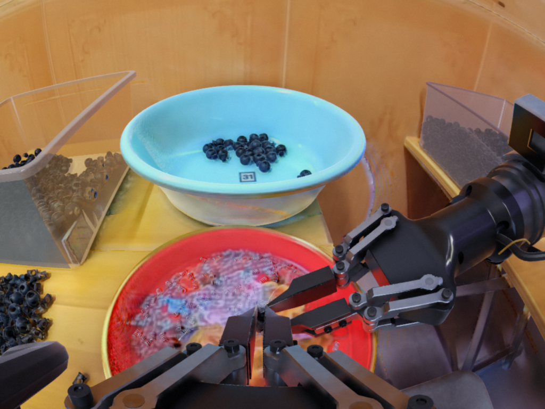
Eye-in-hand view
* **gripper lateral delta to the red round tray seen at (237, 240) (centimeters):** 3.0 left
* **the red round tray seen at (237, 240) vertical misalignment, end effector frame (centimeters):** 1.9 up
